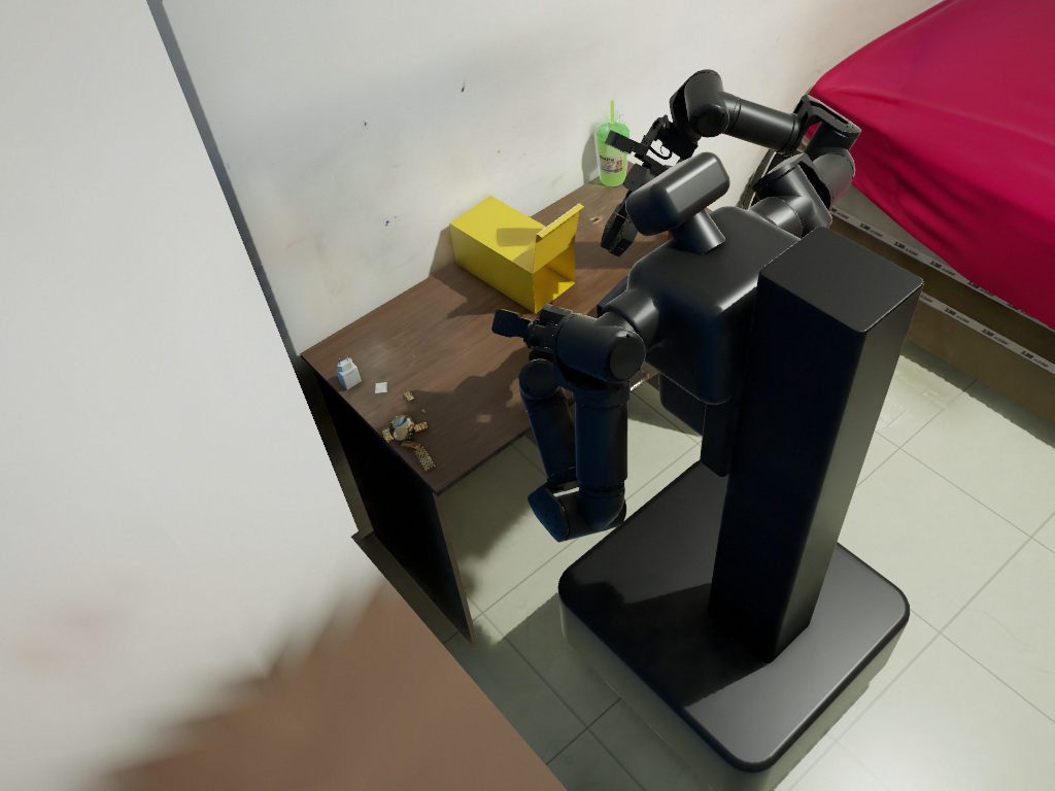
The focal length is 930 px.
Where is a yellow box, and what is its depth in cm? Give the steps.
Location: (486, 238)
Edge pixels: (454, 250), (574, 259)
Apparent size = √((574 − 454)² + (259 − 250)²) = 120 px
Real size ≈ 29.2 cm
Distance from the camera = focal length × real size / apparent size = 930 × 29.2 / 120 = 226.3 cm
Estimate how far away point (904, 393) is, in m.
2.847
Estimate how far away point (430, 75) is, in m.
1.887
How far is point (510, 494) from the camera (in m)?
2.713
